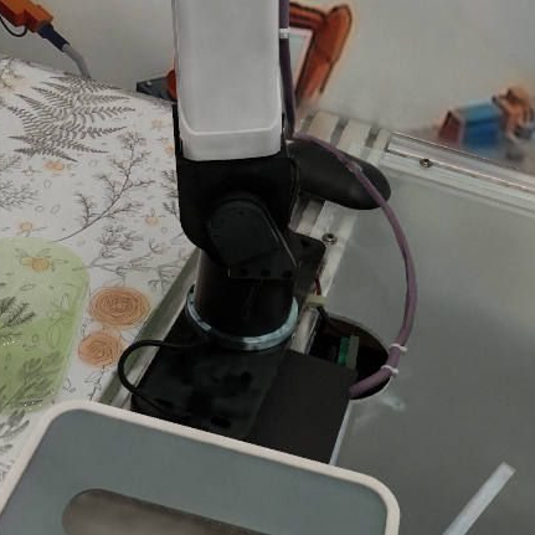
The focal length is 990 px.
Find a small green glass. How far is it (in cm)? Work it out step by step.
Location: (26, 307)
Edges: (18, 237), (18, 414)
Size in the image = 414 − 237 = 177 px
Physical size ≈ 10.0 cm
Distance from the camera = focal length × physical size ÷ size in the image = 990 × 10.0 ÷ 177 = 55.9 cm
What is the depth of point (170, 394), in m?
0.576
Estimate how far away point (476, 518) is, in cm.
55.9
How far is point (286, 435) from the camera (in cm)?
57.8
